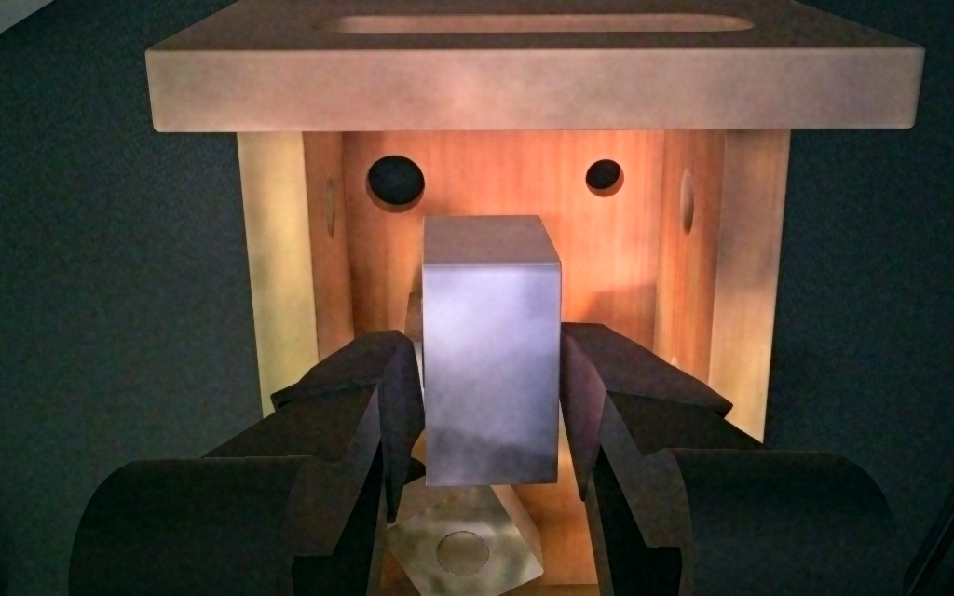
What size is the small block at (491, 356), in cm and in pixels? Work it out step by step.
True size ≈ 4.8 cm
Endpoints: (491, 215), (491, 485)
Size in pixels = 485 - 215 = 270 px
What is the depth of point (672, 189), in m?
0.285
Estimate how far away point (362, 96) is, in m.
0.165
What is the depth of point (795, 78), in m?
0.165
